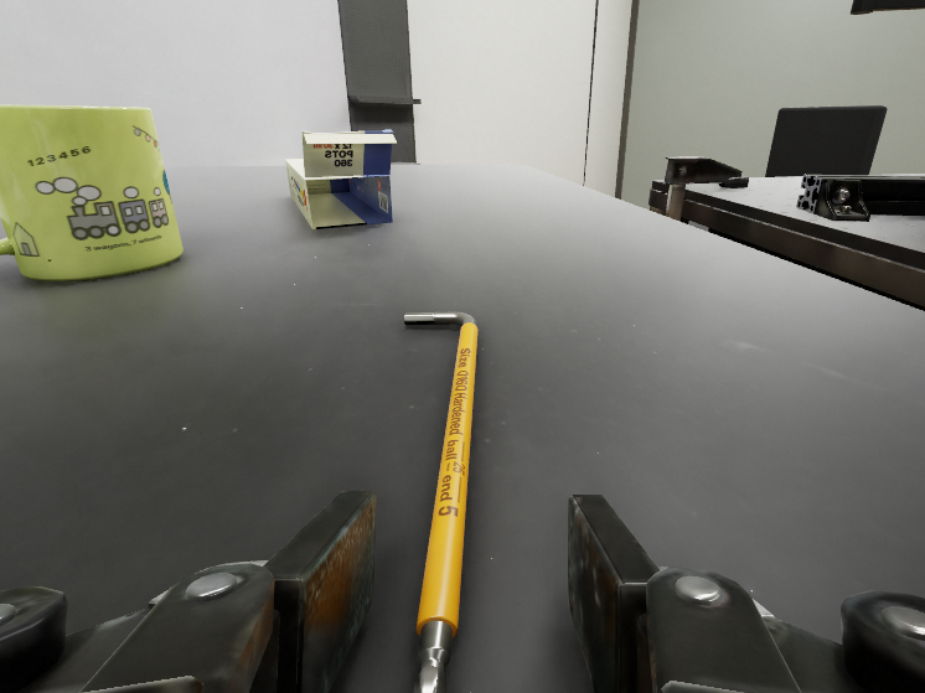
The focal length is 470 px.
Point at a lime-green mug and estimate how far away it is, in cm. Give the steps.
Location: (65, 206)
Edges: (30, 105), (30, 278)
Apparent size = 278 − 105 = 173 px
Actual size ≈ 9.8 cm
Distance = focal length × actual size / apparent size = 470 × 9.8 / 173 = 26.6 cm
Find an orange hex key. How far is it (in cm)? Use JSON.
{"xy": [435, 613], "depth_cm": 8.5}
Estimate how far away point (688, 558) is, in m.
0.105
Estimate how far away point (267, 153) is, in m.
1.311
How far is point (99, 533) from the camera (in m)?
0.110
